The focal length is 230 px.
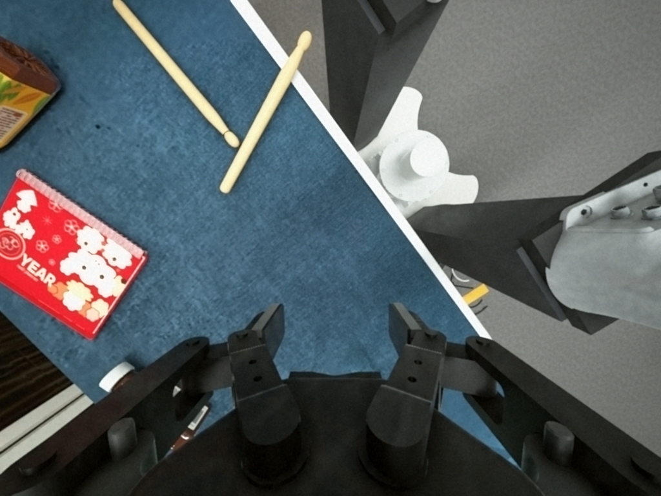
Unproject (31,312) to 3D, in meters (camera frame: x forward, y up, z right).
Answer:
(0.384, -0.106, -0.493)

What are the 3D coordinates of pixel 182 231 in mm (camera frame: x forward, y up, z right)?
(357, 25, -227)

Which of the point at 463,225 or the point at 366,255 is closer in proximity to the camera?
the point at 366,255

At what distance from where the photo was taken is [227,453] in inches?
2.04

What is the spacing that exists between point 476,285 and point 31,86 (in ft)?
4.53

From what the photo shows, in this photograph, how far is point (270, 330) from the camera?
0.12 m

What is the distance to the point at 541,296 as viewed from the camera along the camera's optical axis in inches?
14.38

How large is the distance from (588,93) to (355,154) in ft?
4.25

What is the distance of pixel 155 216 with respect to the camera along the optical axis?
0.35m

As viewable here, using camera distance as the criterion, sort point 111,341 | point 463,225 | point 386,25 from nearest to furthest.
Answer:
point 386,25 < point 111,341 < point 463,225

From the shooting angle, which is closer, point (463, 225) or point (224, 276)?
point (224, 276)

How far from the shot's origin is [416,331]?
0.11 metres

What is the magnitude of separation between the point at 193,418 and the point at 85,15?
52.4cm

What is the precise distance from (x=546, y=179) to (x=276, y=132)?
122.7cm

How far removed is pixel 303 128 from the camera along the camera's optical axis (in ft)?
1.08

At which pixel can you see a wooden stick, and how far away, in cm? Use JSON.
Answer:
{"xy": [250, 144], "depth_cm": 32.1}

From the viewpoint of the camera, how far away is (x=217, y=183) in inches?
13.55

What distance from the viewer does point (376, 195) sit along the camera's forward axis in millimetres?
340
